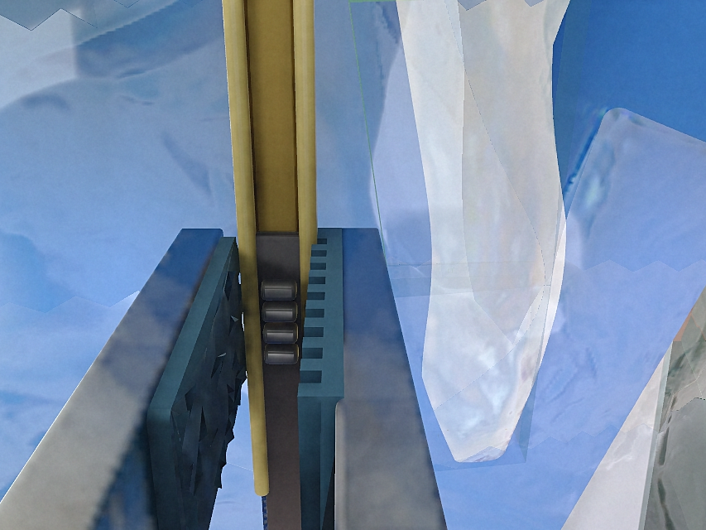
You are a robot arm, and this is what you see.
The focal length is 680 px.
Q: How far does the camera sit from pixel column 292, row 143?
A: From where the picture was taken, pixel column 292, row 143 is about 3.4 in away.
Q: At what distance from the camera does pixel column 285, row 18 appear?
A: Judging by eye, pixel column 285, row 18 is 3.2 in from the camera.
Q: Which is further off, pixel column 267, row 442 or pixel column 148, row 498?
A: Between pixel column 148, row 498 and pixel column 267, row 442, the one that lies farther from the camera is pixel column 267, row 442.
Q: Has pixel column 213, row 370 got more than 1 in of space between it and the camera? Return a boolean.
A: true
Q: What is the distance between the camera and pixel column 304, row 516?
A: From where the picture was taken, pixel column 304, row 516 is about 2.5 in away.
